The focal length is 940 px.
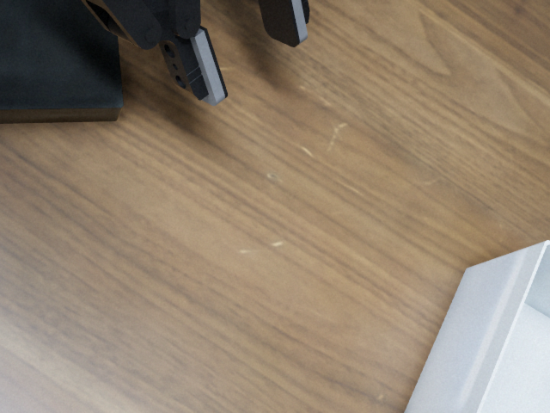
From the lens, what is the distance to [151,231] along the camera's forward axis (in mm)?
466

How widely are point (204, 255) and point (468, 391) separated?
14.4cm

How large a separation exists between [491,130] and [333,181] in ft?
0.34

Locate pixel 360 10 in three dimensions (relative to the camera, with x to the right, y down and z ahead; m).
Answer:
(0.048, -0.110, 0.529)

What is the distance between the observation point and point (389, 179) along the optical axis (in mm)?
510

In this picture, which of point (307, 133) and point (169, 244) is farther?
point (307, 133)

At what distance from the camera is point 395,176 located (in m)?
0.51

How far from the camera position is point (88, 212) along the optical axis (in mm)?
459

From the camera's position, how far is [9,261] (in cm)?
44.3

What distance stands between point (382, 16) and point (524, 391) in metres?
0.22

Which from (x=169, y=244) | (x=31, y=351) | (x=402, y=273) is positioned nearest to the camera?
(x=31, y=351)

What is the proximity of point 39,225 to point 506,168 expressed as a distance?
259 millimetres

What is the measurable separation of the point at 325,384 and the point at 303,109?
0.14 m

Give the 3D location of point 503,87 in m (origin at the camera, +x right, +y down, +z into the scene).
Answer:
(0.132, -0.069, 0.545)

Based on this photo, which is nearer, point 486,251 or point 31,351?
point 31,351

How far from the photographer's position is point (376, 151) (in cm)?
51.2

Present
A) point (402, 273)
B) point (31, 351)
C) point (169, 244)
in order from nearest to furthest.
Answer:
1. point (31, 351)
2. point (169, 244)
3. point (402, 273)

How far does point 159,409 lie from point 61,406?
0.04 m

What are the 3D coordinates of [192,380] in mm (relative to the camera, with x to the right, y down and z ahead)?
(-40, 84, 455)

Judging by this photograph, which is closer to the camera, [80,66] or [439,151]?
[80,66]

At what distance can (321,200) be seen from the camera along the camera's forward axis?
1.628 feet

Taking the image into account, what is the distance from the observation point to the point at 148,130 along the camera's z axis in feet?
1.57

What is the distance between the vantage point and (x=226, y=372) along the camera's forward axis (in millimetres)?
461
